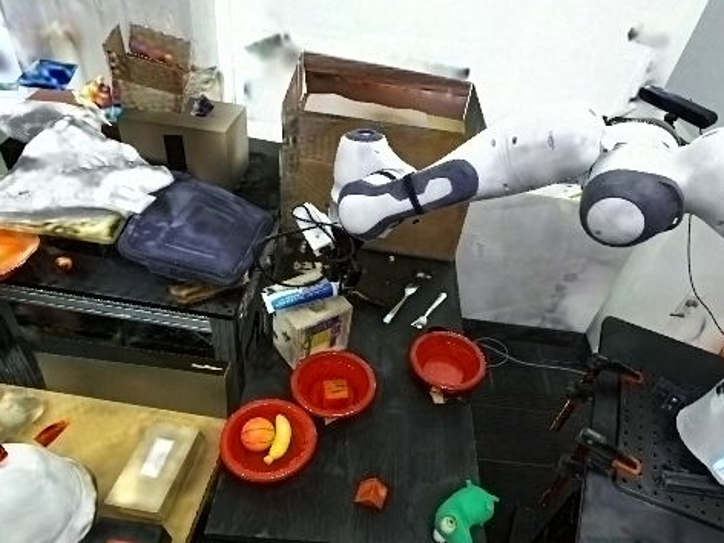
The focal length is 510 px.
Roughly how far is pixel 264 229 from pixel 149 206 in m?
0.266

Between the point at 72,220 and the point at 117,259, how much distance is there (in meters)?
0.120

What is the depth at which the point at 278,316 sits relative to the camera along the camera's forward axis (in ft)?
3.656

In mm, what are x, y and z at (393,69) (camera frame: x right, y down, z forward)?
(101, -607, 1612)

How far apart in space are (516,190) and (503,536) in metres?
1.355

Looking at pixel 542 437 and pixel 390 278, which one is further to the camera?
pixel 542 437

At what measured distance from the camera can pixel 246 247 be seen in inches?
49.37

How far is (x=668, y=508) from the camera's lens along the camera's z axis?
76.5 cm

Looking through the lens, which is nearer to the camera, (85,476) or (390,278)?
(85,476)

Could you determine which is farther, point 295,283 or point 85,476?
point 295,283

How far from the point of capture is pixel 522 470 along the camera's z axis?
5.976 ft

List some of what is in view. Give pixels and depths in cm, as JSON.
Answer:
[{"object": "red bowl", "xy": [453, 361], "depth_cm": 121.4}, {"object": "narrow cardboard box", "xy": [152, 496], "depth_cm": 83.0}, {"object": "dark blue plastic lid", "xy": [190, 249], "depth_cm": 118.7}, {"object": "toothpaste tube", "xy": [290, 295], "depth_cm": 108.1}]

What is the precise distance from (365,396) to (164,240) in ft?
1.864

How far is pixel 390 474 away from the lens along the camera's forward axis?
38.25 inches

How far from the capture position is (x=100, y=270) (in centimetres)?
120.1

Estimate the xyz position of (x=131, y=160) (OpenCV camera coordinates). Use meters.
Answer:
(-0.556, -0.264, 1.319)

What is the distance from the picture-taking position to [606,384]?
38.08 inches

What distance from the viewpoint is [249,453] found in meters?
0.978
